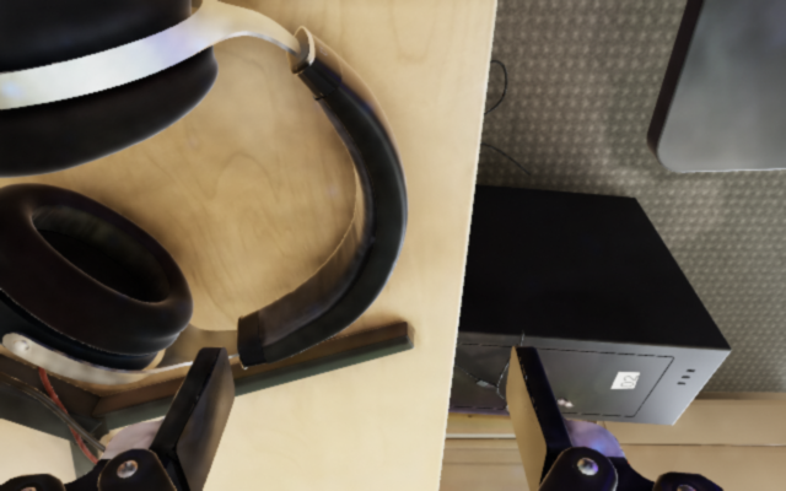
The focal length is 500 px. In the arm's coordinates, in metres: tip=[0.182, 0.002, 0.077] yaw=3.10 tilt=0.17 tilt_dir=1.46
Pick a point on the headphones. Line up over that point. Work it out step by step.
Headphones: pixel (80, 325)
Spot straight below the gripper: (379, 198)
Error right in the picture ~ -0.128 m
Error up in the picture ~ -0.035 m
Picture right, in the arm's axes = (cos(yaw), sin(yaw)) = (cos(3.10), sin(3.10)) = (-0.999, 0.042)
Picture up, in the arm's axes = (-sin(yaw), cos(yaw)) = (-0.042, -0.999)
Move = error right * picture right + error up * picture up = -0.128 * (-0.999, 0.042) + (-0.035) * (-0.042, -0.999) = (0.129, 0.030) m
Goal = tip + move = (0.182, 0.002) + (0.129, 0.030) = (0.311, 0.032) m
Distance to move = sqrt(0.129**2 + 0.030**2) = 0.132 m
Lined up to begin with (within 0.02 m)? 0.132 >= 0.02, so no
